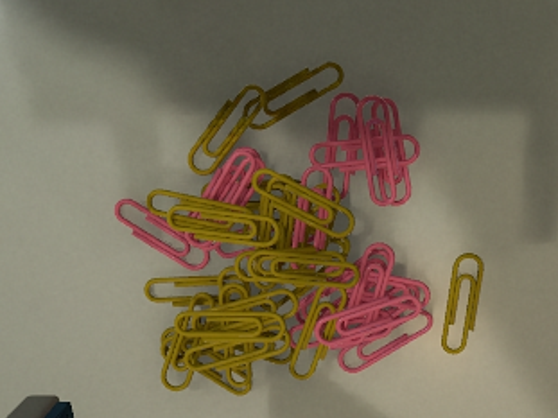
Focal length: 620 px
depth to the spot at pixel (x=253, y=262) (millimetres):
169
depth to the spot at pixel (x=363, y=160) (millimetres):
162
depth to the spot at pixel (x=368, y=280) (millimetres):
167
depth to the yellow paper clip at pixel (x=472, y=307) (millimetres):
170
depth to the pink paper clip at pixel (x=219, y=176) (millimetres):
163
depth to the spot at pixel (x=368, y=338) (millimetres):
170
the yellow paper clip at pixel (x=472, y=307)–the pink paper clip at pixel (x=219, y=176) distance (millimetres):
78
depth at the spot at pixel (x=372, y=305) (millimetres):
164
